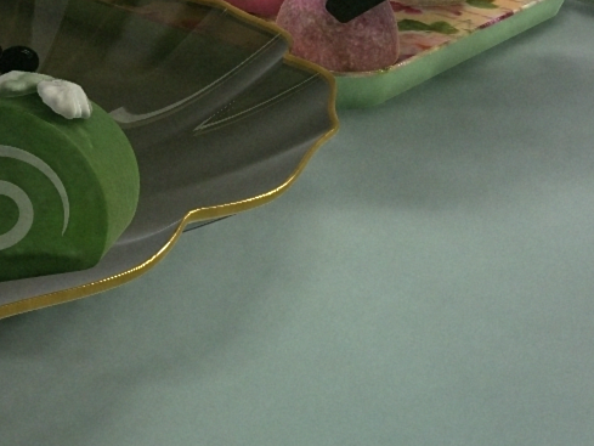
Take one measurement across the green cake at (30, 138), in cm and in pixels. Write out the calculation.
True size ≈ 5.8 cm
Endpoints: (30, 48), (30, 278)
Size in pixels = 278 − 48 = 230 px
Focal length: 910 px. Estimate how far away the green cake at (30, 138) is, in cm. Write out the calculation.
Depth = focal length × true size / size in pixels = 910 × 5.8 / 230 = 22.9 cm
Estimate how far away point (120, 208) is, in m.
0.23
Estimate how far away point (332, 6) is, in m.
0.36
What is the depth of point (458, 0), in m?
0.48
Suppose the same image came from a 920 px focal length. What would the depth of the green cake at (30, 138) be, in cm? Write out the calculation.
Depth = focal length × true size / size in pixels = 920 × 5.8 / 230 = 23.2 cm
